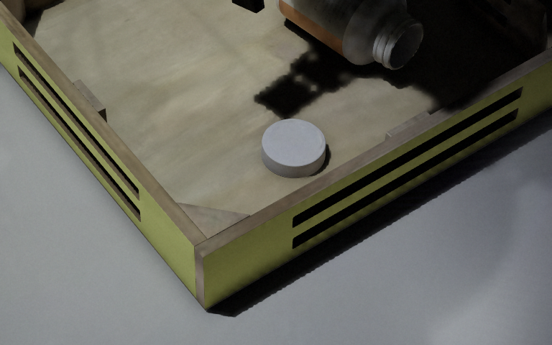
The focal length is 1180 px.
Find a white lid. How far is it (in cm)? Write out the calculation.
Position in the image: (279, 151)
Edge pixels: (261, 148), (325, 148)
Apparent size = 325 - 261 = 64 px
Real size ~ 3.9 cm
Distance from the camera = focal length * real size / apparent size = 1180 * 3.9 / 64 = 71.9 cm
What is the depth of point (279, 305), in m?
0.66
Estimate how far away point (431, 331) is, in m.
0.65
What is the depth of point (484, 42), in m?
0.80
